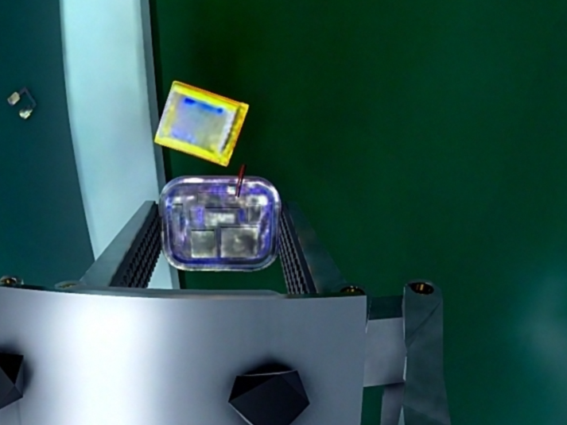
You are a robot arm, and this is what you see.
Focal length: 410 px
### Compute the depth of the point at (85, 242) in camera coordinates.
A. 6.5 cm B. 11.4 cm C. 19.9 cm
C.

### please estimate depth for the point at (53, 94)
A. 9.7 cm B. 17.1 cm
B.

### How far into the scene is the clear rounded rectangular module seen at (227, 226), counting from the camera?
A. 11.1 cm B. 16.8 cm
B.

### Check whether the distance from the camera to the point at (247, 17) is below 33 cm.
A. Yes B. No
A.

### So how far away from us is the point at (436, 21) in this picture?
A. 20.0 cm B. 131.5 cm C. 37.5 cm D. 70.2 cm
A.

